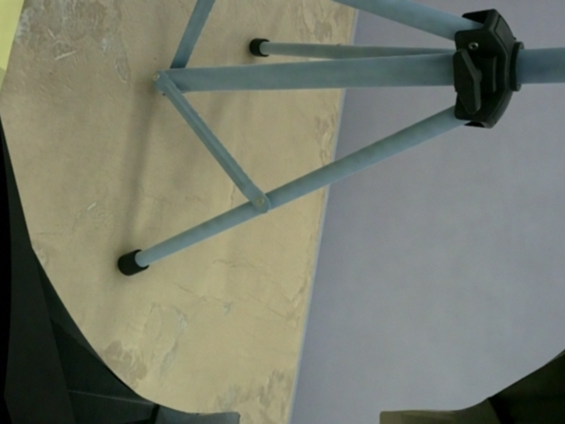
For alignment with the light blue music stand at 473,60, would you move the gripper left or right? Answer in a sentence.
To reach the light blue music stand, the hand has to go right.

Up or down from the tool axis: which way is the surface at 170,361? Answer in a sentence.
In the gripper's frame, pointing straight at the surface at 170,361 requires the gripper to move down.

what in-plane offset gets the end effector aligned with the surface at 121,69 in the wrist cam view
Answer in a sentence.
To face the surface at 121,69 head-on, the hand should translate 14.7 centimetres left and 4.3 centimetres up.

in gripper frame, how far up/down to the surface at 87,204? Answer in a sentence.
The gripper's vertical error to the surface at 87,204, expressed in its own frame, is 5.5 centimetres down.

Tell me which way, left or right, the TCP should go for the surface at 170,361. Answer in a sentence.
The side of the gripper that the surface at 170,361 is on is the left.

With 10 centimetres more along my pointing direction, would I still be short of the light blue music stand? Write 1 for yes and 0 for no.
1

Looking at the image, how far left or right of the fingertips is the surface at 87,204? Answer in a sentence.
The arm's lateral step to align the jaws with the surface at 87,204 is 16.9 centimetres left.

